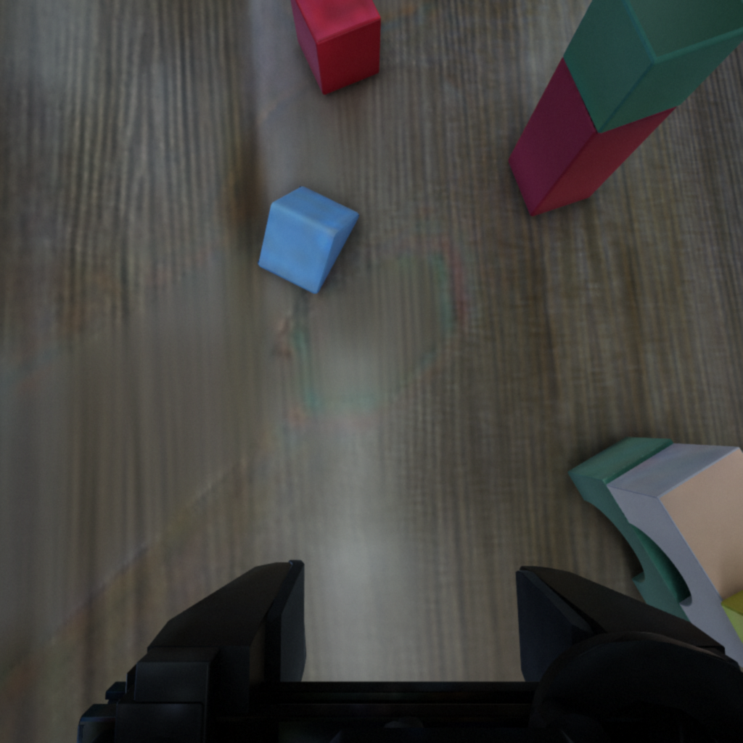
The point at (683, 330): left or right of the hand?
right

Give the vertical distance between the gripper's pointing direction and the red cube in the hand-mounted camera view. Give it in metres. Count up as positive.
0.200

Nearest to the fingers out of the red block @ (568, 152) and the point at (397, 83)?
red block @ (568, 152)

How far sideways must you move the gripper to be aligned with the red cube? Give it in metres. Count left as positive.
0.022

In the wrist camera image, what side-to-side and up-down translation aligns the tool tip with the blue triangular block @ (300, 218)? Give it in metres. Positive means left and up.
0.038, 0.128

Gripper-to-point at (547, 201) alignment offset, please. Give it in metres. Use signs: + is left and up.
-0.064, 0.139

